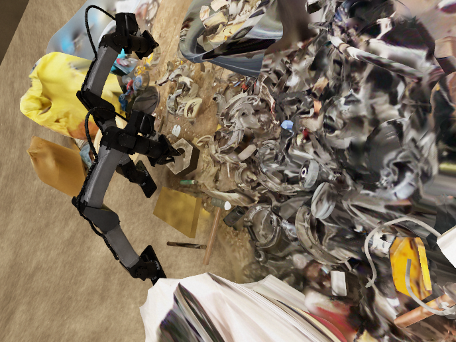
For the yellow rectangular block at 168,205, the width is 13.8 centimetres.
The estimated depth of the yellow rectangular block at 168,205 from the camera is 109.6 centimetres.
